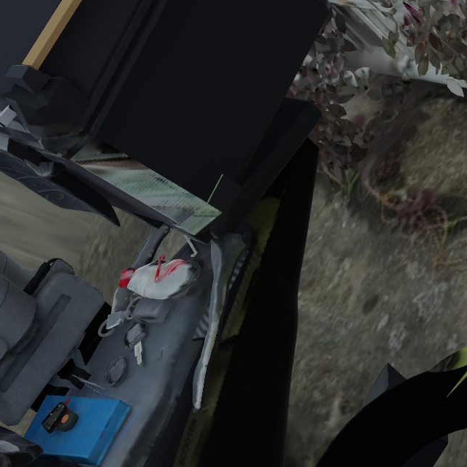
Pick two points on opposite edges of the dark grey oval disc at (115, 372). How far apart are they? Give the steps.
Actual size ≈ 4.0 cm
Endpoints: (107, 385), (125, 358)
Size in pixels = √((125 − 107)² + (385 − 358)²) = 32 px
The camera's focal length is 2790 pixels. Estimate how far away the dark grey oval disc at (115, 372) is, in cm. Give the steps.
Distance = focal length × actual size / size in pixels = 2790 × 4.0 / 32 = 348.8 cm
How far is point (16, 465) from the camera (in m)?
3.30
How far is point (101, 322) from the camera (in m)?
3.68
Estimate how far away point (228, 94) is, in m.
3.19
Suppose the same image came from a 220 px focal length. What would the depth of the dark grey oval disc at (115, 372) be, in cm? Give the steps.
Distance = focal length × actual size / size in pixels = 220 × 4.0 / 32 = 27.5 cm
